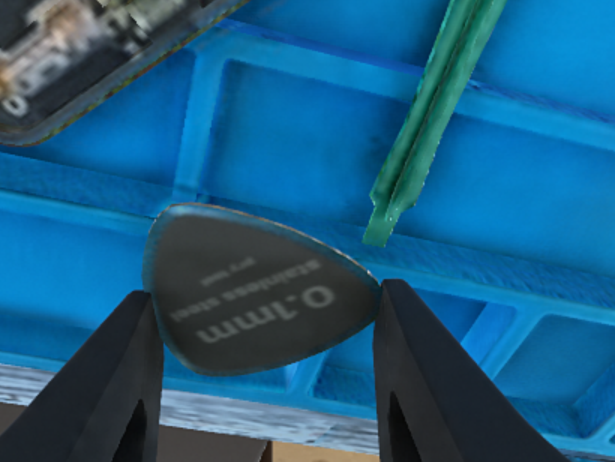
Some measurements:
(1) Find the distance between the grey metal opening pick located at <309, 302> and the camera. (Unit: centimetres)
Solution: ~8.7cm
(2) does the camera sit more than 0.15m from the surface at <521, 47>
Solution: Nope
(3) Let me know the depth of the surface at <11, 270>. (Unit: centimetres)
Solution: ~13.6cm
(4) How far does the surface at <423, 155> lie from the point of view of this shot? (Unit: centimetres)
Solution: ~11.0cm
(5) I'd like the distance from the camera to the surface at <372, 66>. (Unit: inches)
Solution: ~4.1in
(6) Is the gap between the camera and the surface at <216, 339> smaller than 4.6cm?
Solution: Nope
